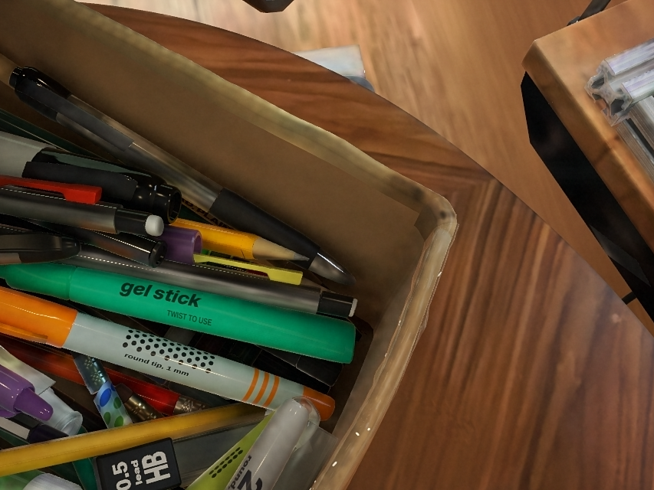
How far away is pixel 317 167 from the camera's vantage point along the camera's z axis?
0.243 m

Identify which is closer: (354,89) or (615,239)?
(354,89)

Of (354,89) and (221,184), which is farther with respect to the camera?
(354,89)

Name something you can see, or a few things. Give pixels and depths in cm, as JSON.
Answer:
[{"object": "marker", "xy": [203, 371], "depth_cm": 26.3}, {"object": "dark grey pencil", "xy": [89, 208], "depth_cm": 25.1}, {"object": "yellow pencil", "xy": [18, 460], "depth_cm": 23.5}]

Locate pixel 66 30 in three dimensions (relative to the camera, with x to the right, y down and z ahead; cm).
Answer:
(-7.6, -6.3, 24.6)

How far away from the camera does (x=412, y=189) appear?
0.231 m

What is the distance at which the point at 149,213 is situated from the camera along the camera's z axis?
25.0cm

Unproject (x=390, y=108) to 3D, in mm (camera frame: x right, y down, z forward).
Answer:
(28, -60, 369)

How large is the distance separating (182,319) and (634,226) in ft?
1.640

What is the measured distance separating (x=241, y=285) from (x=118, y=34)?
0.272 ft

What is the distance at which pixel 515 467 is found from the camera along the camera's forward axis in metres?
0.316

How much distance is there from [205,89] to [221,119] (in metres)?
0.012

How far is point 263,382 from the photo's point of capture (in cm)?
26.7

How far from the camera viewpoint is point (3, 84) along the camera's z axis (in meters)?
0.298

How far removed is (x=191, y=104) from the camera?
0.248m

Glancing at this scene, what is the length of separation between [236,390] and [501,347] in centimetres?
11.9

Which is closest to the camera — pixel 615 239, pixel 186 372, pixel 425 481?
pixel 186 372

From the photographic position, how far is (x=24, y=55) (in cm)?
26.9
